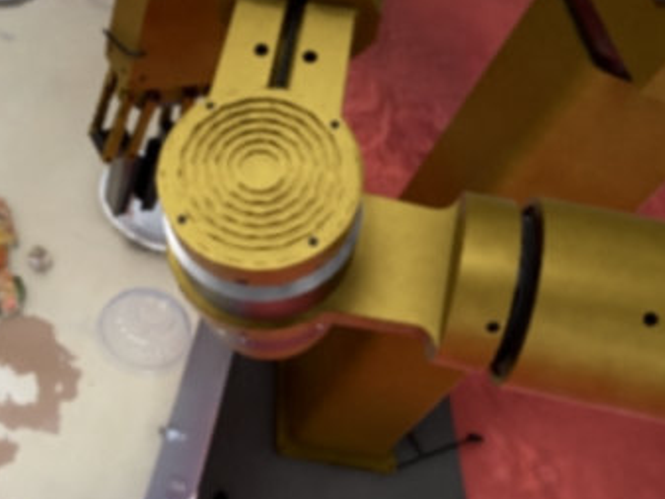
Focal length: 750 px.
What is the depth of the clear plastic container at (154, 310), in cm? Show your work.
Actual size: about 7.8 cm
Edge pixels: (94, 333), (191, 333)
Apparent size = 191 - 94 = 97 px
Depth = focal length * actual size / apparent size = 750 * 7.8 / 97 = 60.3 cm
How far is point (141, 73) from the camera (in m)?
0.496
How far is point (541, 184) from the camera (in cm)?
71.5
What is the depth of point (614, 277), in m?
0.277
